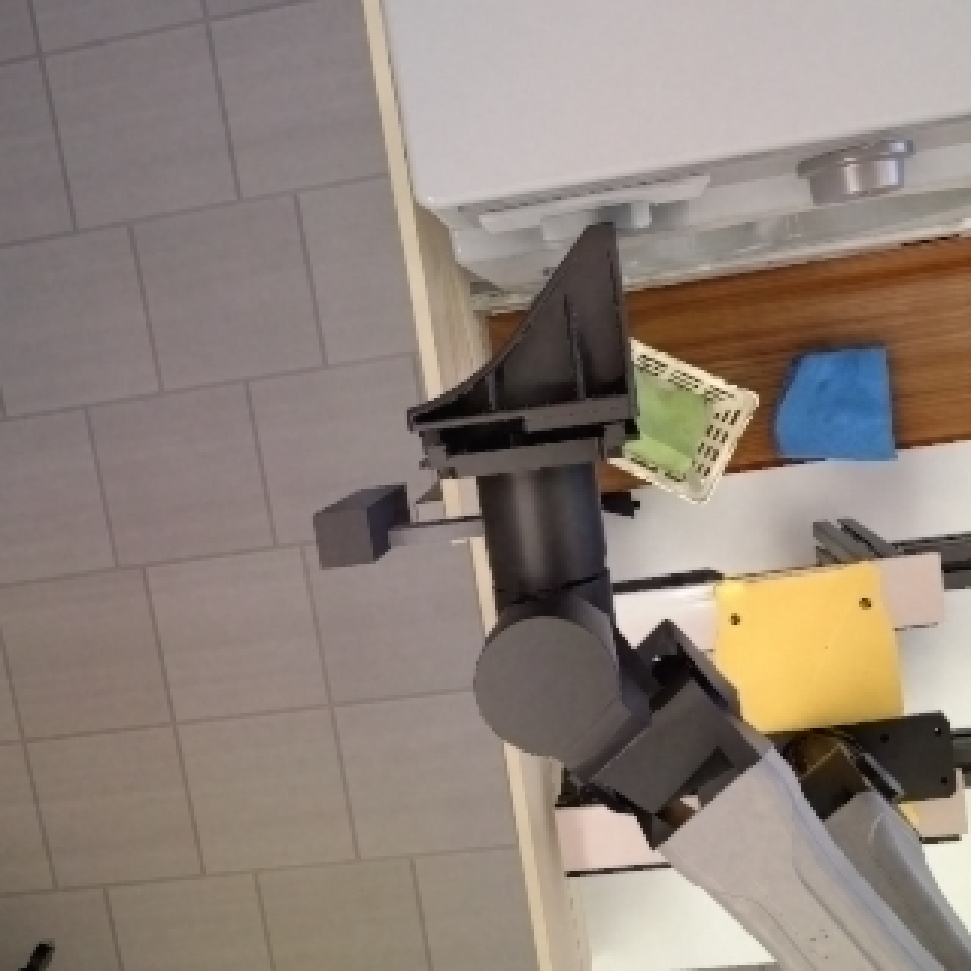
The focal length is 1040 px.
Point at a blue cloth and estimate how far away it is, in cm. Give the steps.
Location: (811, 405)
Edge pixels: (774, 415), (888, 402)
Size in the image = √((888 - 774)² + (415 - 402)²) = 115 px
Real size ≈ 9.4 cm
Depth = focal length × real size / size in the image = 1040 × 9.4 / 115 = 85.0 cm
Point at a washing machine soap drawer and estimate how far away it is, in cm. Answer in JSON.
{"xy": [632, 213], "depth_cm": 47.1}
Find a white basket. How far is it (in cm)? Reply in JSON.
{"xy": [702, 496], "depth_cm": 86.0}
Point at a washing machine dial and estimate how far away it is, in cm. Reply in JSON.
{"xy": [832, 174], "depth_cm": 44.9}
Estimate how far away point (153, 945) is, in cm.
201.8
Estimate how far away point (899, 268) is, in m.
0.871
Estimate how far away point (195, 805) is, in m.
1.968
